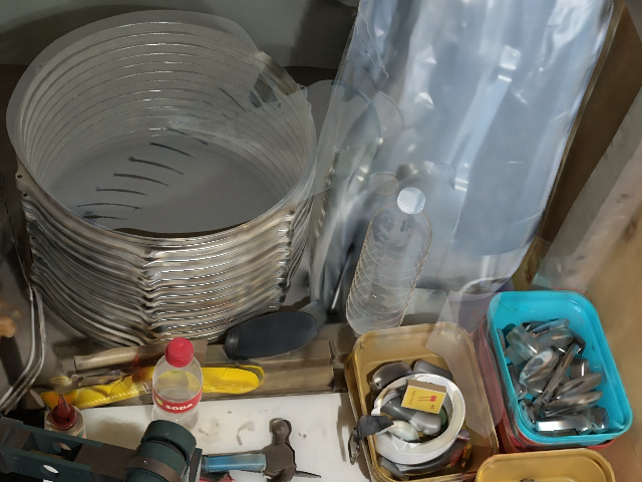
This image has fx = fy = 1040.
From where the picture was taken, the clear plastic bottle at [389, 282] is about 1.26 metres away.
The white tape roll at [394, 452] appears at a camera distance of 1.23 metres.
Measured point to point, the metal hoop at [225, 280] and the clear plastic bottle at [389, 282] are 0.20 metres apart.
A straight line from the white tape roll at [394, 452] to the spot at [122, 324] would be 0.37 metres long.
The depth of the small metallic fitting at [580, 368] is 1.30 metres.
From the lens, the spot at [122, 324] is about 1.31 metres away.
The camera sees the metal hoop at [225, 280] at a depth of 1.25 metres.
